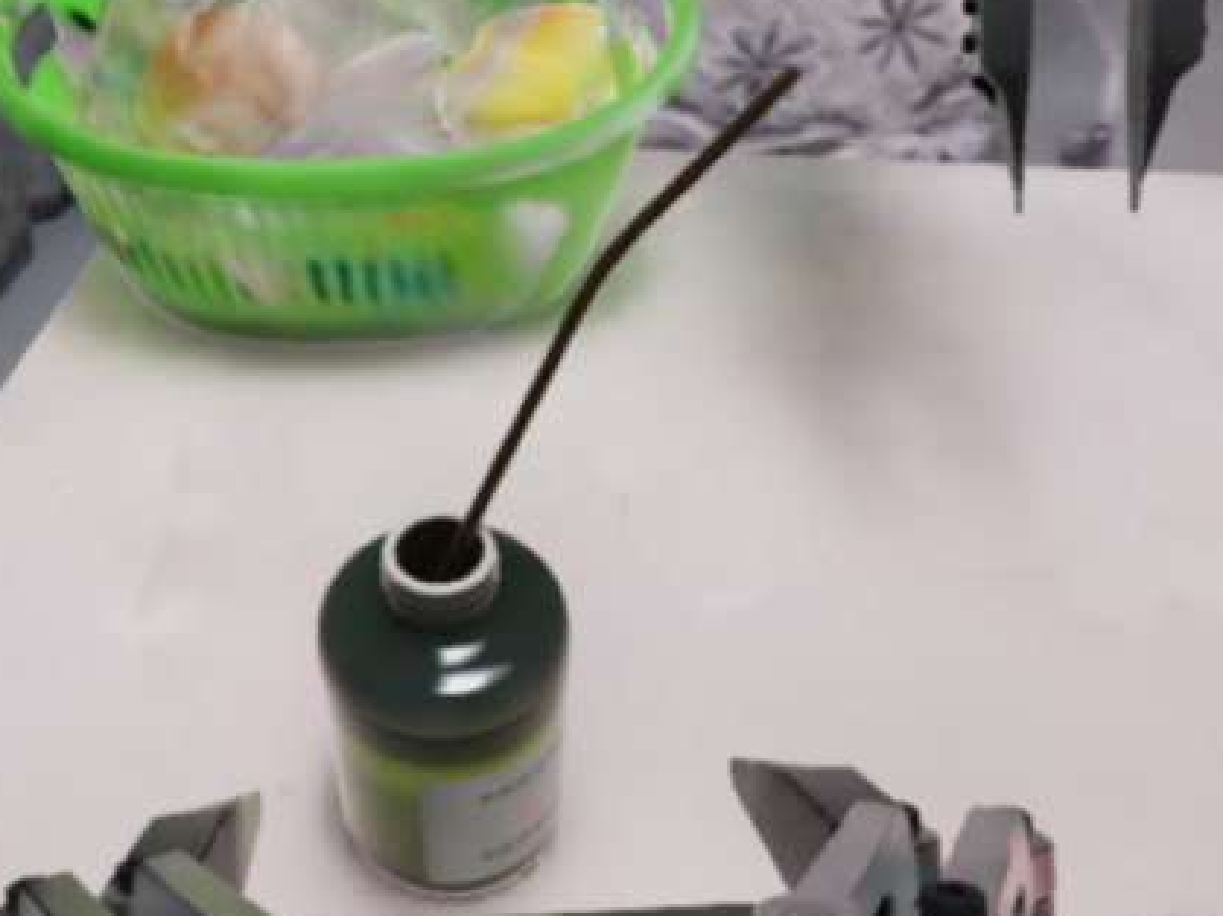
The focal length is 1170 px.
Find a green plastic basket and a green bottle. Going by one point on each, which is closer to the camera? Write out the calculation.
Green plastic basket: at (322, 220), depth: about 41.5 cm
Green bottle: at (398, 701), depth: about 24.8 cm
Compare the depths: 24.8 < 41.5
Closer: green bottle
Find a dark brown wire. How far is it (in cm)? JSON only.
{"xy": [690, 170], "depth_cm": 22.5}
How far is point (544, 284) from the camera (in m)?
0.47
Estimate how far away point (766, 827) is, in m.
0.20
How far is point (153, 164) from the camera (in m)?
0.40
